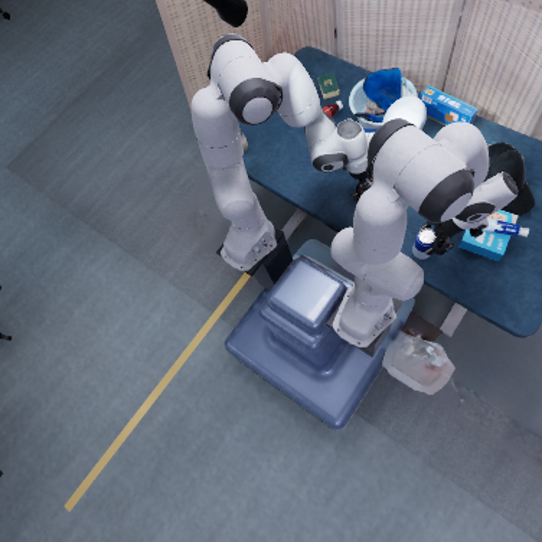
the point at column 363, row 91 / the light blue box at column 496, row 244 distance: 2.6 ft
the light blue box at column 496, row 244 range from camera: 4.1 ft
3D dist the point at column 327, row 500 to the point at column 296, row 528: 0.6 ft
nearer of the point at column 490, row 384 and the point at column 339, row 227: the point at column 339, row 227
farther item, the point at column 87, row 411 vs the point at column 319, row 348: the point at column 87, row 411
